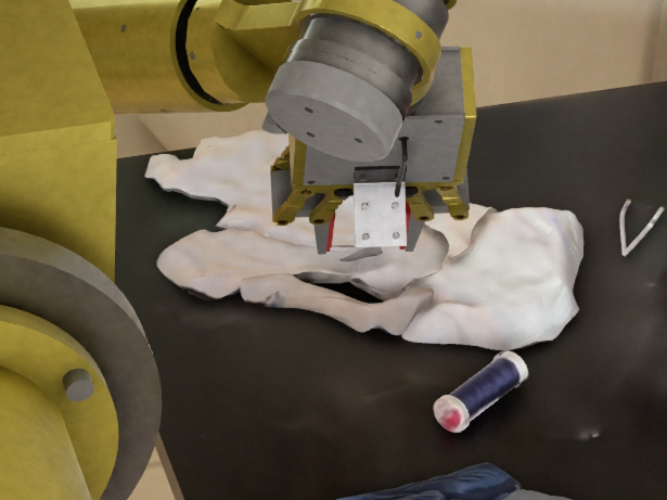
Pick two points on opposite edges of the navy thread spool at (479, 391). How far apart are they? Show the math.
Real span: about 6.2 cm
Opposite edges: (439, 423), (522, 360)
Span in the image = sqrt((522 - 439)^2 + (423 - 360)^2) = 104 px
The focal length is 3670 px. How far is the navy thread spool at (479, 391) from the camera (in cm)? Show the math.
Depth = focal length * real span / span in the image = 3670 * 6.2 / 104 = 218.8 cm
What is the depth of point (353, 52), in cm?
168.0
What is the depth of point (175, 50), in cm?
176.4
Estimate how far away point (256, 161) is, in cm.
217.7
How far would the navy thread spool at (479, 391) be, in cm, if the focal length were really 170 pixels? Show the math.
Depth = focal length * real span / span in the image = 170 * 6.2 / 104 = 10.1 cm
